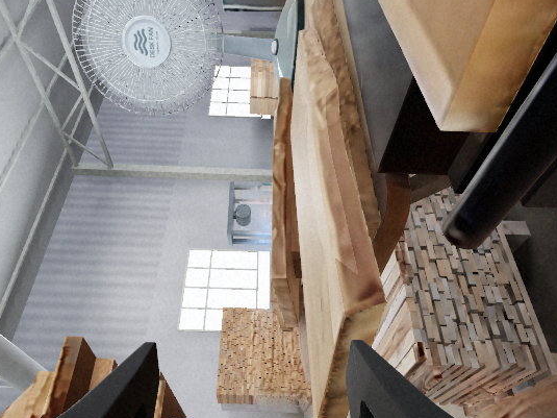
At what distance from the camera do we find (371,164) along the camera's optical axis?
368 mm

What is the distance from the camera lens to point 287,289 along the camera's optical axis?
0.586 meters

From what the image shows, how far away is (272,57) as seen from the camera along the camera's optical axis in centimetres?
112.6

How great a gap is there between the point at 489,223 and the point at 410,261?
1226 mm

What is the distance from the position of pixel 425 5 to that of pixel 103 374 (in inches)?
19.65

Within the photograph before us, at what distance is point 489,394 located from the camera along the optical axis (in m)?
1.466

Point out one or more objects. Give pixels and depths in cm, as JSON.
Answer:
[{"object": "fan", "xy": [138, 62], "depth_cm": 95.2}, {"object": "brown plank", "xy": [280, 205], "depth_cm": 62.4}, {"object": "dark metal rail", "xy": [556, 90], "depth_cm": 19.7}]

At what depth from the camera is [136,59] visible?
0.951m

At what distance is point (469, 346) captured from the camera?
4.153 feet

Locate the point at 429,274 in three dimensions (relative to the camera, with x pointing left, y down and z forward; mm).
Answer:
(-503, 220, 1406)

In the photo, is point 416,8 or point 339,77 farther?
point 339,77

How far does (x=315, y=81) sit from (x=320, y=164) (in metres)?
0.119

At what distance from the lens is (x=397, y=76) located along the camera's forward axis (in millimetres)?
272

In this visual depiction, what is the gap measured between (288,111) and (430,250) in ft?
2.938

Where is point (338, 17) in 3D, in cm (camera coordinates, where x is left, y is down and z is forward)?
(-7.8, -24.7, 54.9)

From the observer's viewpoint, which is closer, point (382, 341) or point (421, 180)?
point (421, 180)

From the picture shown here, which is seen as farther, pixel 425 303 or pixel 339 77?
pixel 425 303

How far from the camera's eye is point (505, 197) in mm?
247
